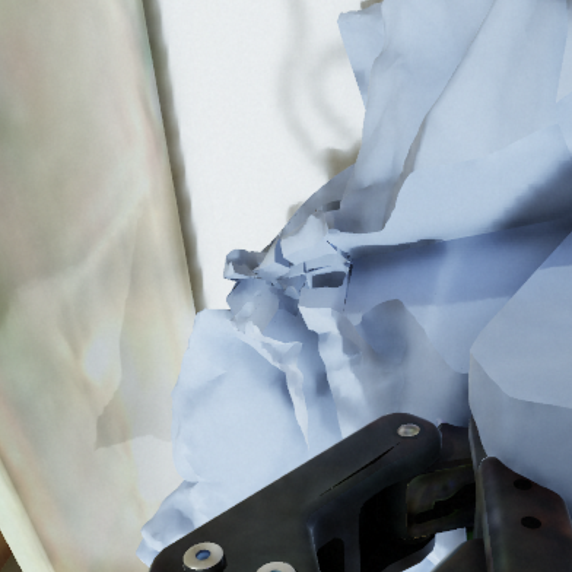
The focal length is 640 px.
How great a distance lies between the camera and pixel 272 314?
0.583 feet

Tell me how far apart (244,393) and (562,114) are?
0.154 m

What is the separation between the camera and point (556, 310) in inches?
4.24

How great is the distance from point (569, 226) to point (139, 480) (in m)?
0.224

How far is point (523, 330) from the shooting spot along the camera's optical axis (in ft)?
0.345

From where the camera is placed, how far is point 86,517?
254 millimetres

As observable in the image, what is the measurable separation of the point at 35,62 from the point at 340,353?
0.125m

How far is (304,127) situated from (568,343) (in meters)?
0.195

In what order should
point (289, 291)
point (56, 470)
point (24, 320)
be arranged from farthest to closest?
point (56, 470)
point (24, 320)
point (289, 291)

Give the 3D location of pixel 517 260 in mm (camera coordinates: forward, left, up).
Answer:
(143, -53, 6)

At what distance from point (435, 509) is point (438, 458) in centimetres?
1.0

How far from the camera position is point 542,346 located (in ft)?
0.324

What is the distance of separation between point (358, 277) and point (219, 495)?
90 mm

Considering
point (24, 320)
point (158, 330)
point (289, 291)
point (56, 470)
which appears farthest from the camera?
point (158, 330)

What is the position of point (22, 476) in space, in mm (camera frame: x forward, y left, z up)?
(214, 83, -61)

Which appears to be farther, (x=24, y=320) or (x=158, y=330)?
(x=158, y=330)

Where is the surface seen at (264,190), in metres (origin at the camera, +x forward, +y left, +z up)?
(0.294, 0.008, 0.041)

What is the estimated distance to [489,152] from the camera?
0.360 feet

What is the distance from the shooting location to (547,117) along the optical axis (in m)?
0.100

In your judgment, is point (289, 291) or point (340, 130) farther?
point (340, 130)

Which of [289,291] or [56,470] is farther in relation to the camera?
[56,470]

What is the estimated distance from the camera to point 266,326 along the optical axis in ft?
0.576

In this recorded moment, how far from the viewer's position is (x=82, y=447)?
24.7 centimetres
